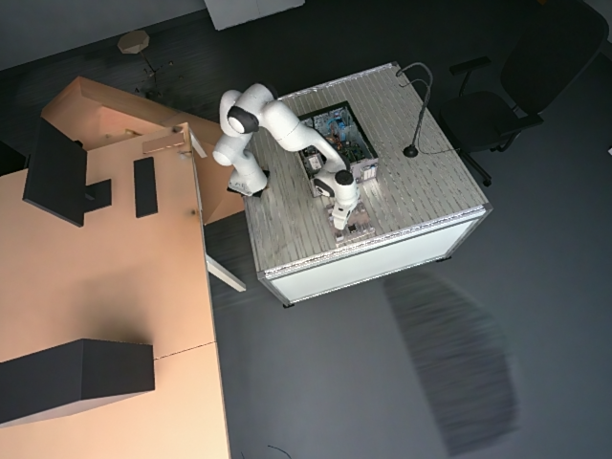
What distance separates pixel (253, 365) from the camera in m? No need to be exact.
2.0m
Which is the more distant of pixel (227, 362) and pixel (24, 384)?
pixel (227, 362)
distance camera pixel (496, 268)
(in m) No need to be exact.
2.1m
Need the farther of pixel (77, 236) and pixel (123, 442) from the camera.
pixel (77, 236)
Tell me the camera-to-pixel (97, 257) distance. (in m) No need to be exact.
1.7m
